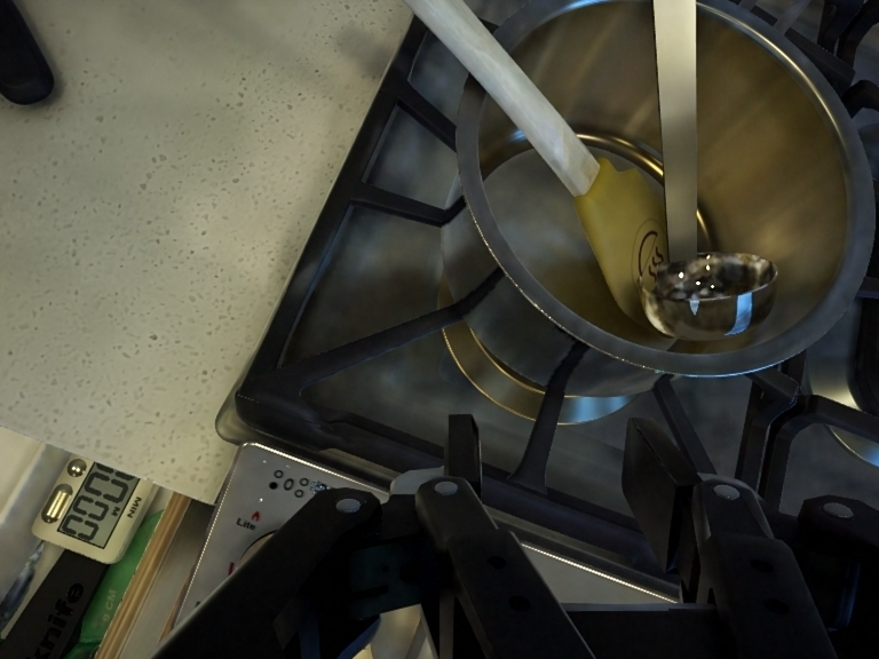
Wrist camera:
What two moves in the plane at right angles to the fingers would put the TCP in line with the steel ladle at column 743, row 294?
Right: 9.3 centimeters, up: 2.2 centimeters

Along the approach axis only, how far from the fingertips to the gas stove at column 283, row 407?
11.8 centimeters

To get the green knife at column 32, row 565 straight ahead of the gripper, up or down in its camera view?
Down

How far from the tips of my gripper is the point at column 137, row 596?
30.6 centimeters

